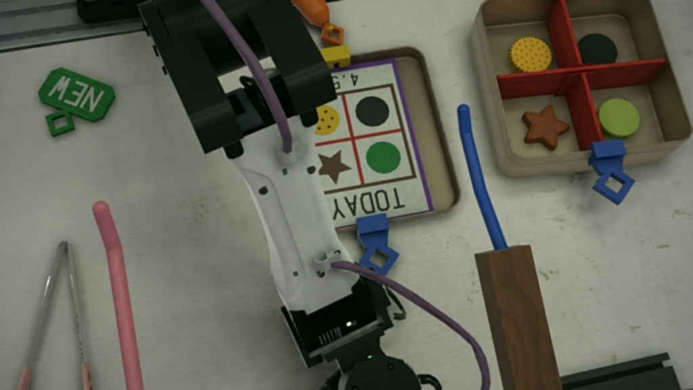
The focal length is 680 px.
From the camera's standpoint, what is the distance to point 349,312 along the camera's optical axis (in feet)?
1.810

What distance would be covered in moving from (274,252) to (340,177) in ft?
0.648

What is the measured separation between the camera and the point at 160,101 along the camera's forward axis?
72.2 cm

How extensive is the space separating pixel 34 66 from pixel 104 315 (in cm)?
28.9

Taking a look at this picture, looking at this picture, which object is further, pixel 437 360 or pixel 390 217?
pixel 390 217

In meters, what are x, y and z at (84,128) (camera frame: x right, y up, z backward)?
(-0.275, 0.070, -0.709)

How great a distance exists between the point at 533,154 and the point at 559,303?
0.516 ft

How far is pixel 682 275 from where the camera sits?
673mm

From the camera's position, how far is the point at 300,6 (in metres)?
0.739

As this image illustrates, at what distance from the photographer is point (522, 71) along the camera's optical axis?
2.418 ft

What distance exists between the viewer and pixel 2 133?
70.5 centimetres

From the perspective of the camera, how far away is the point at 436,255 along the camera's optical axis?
67.3 centimetres

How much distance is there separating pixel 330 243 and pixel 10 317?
13.69 inches

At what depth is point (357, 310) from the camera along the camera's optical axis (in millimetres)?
554

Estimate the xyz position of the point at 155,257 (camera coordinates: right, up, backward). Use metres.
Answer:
(-0.188, -0.062, -0.665)

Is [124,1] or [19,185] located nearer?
[19,185]
